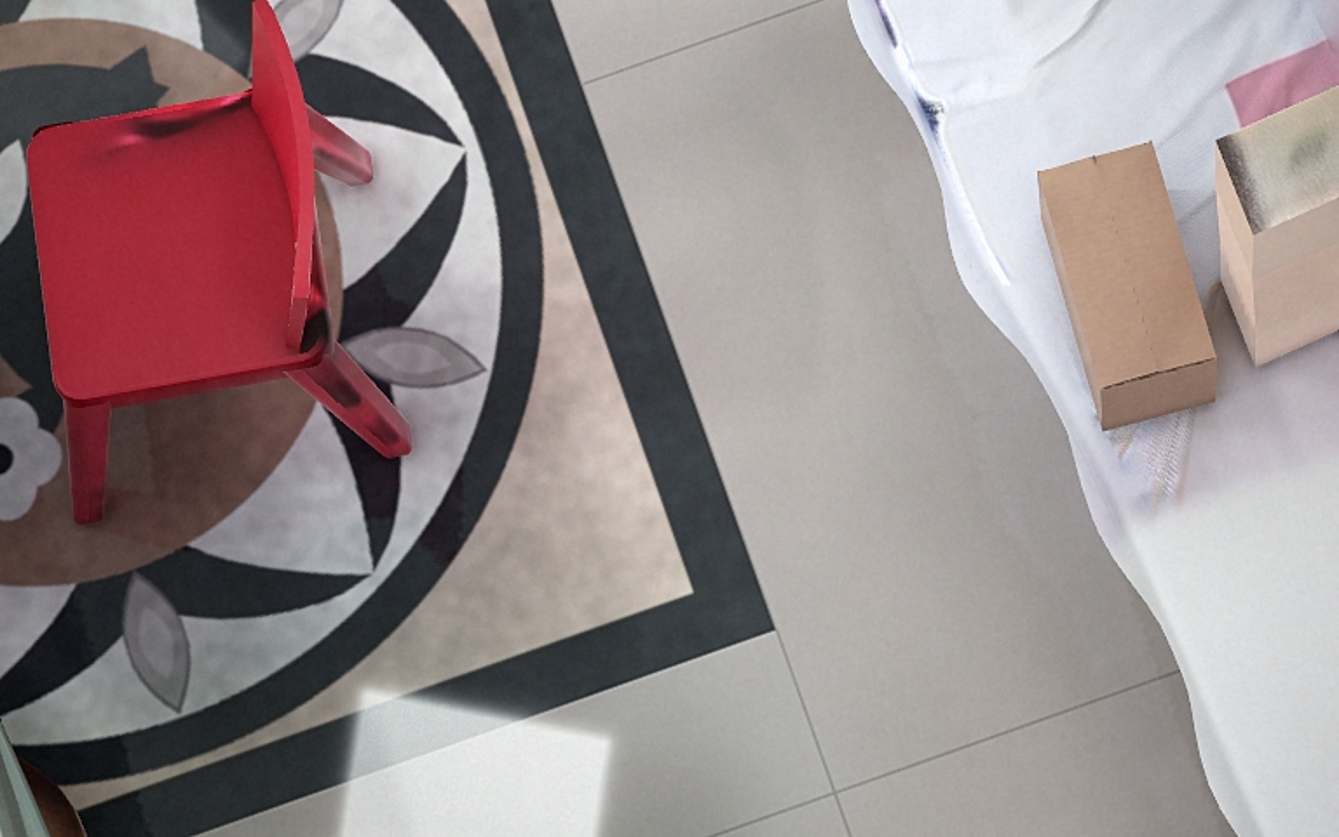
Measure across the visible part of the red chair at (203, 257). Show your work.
Real size ~ 27.9 cm
Edges: (40, 281), (320, 241)
Apparent size = sqrt((320 - 40)**2 + (281 - 241)**2) = 283 px
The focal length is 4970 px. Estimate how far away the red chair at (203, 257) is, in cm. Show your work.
Depth = focal length * real size / apparent size = 4970 * 27.9 / 283 = 490.0 cm
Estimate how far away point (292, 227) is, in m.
4.869
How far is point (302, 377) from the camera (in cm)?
485.9
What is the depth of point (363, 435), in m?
5.026
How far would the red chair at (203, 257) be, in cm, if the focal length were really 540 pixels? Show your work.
Depth = focal length * real size / apparent size = 540 * 27.9 / 283 = 53.2 cm
